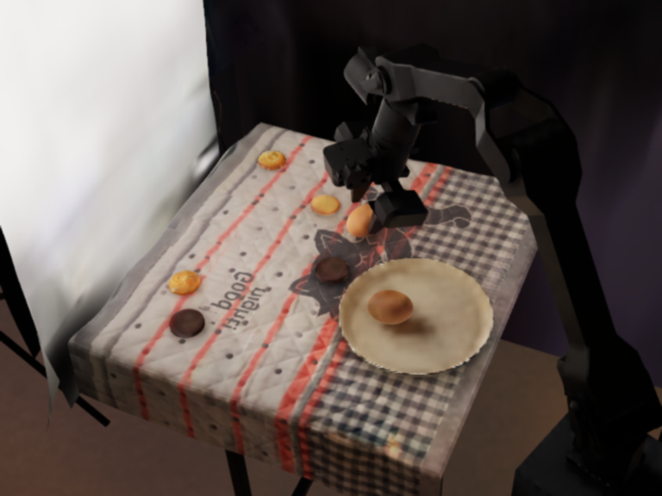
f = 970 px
<question>If I'm looking through this camera, how far away is the dark brown round cookie at (339, 269)?
Options: 0.74 m | 1.31 m</question>
<answer>1.31 m</answer>
<question>What depth does the camera see the swirled golden cookie at (189, 282) at?
Options: 1.30 m | 2.57 m | 0.34 m | 0.66 m</question>
<answer>1.30 m</answer>
<question>Estimate the camera's range to the plain yellow round cookie at (329, 207).
Options: 0.88 m | 1.40 m</question>
<answer>1.40 m</answer>
<question>What is the range offset of the point at (429, 288) behind the point at (627, 495)?
Options: 0.93 m | 0.45 m | 0.22 m</question>
<answer>0.22 m</answer>
<question>In terms of depth, which comes first from the camera: the point at (353, 313) or the point at (40, 371)?
Options: the point at (353, 313) | the point at (40, 371)</question>
<answer>the point at (353, 313)</answer>
<question>Measure the plain yellow round cookie at (329, 207) to the brown egg at (392, 302), straight line.
Options: 0.15 m | 0.10 m | 0.37 m | 0.24 m</question>
<answer>0.24 m</answer>
